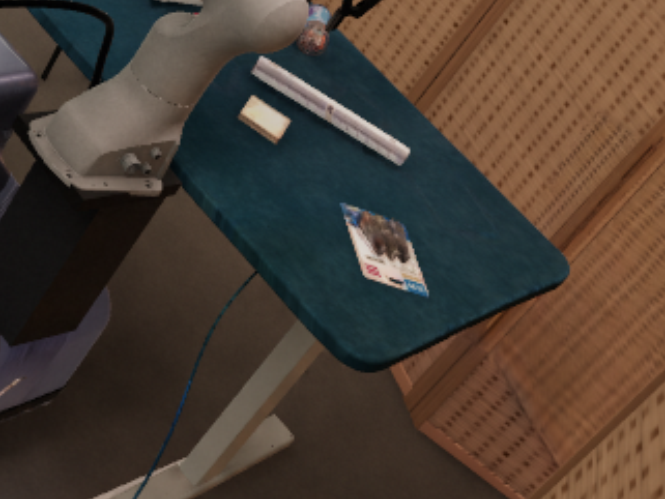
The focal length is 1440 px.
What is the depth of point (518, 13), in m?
3.186
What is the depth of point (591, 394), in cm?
303.5
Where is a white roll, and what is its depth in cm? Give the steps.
Location: (361, 131)
Edge pixels: (256, 64), (405, 157)
Apparent size = √((405 − 256)² + (157 − 64)²) = 176 px
Actual size ≈ 30.6 cm
Depth = focal length × actual size / apparent size = 1440 × 30.6 / 176 = 250.4 cm
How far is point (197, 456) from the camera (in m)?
2.697
